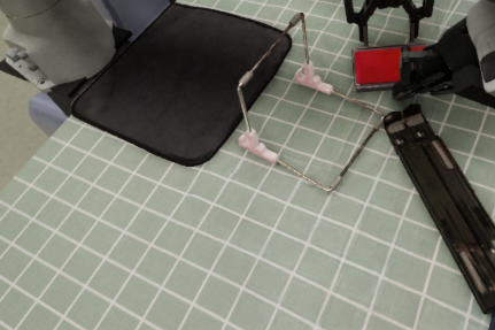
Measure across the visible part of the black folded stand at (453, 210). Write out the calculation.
Physical size: about 6.1 cm
Opposite edges: (434, 223), (477, 196)
Size in the image = sqrt((477 - 434)^2 + (223 - 196)^2) = 51 px
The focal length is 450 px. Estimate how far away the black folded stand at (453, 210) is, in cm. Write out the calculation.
Depth = focal length * physical size / size in the image = 450 * 6.1 / 51 = 53.8 cm
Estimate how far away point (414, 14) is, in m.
0.69
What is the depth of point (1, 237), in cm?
63.6
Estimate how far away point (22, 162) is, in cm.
168.5
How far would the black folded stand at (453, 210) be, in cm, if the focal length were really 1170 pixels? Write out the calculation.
Depth = focal length * physical size / size in the image = 1170 * 6.1 / 51 = 139.9 cm
